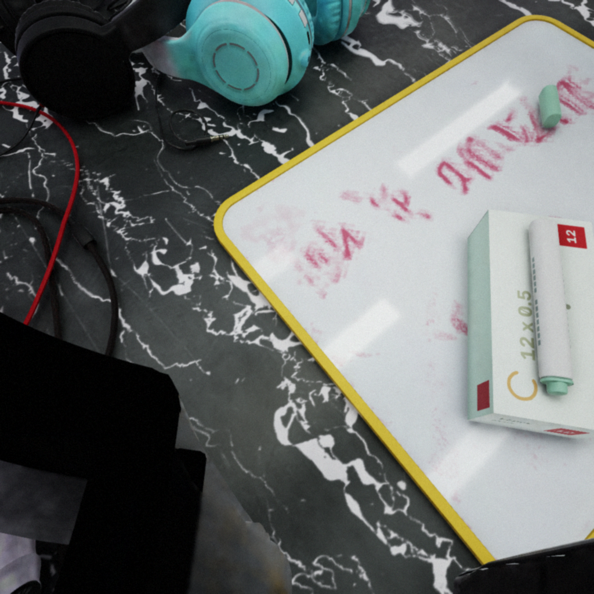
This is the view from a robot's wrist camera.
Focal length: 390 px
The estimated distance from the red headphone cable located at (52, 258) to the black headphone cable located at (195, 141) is 0.13 metres.
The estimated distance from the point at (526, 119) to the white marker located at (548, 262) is 0.16 metres.
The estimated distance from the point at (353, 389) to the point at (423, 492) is 0.06 metres.
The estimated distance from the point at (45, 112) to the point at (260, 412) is 0.30 metres.
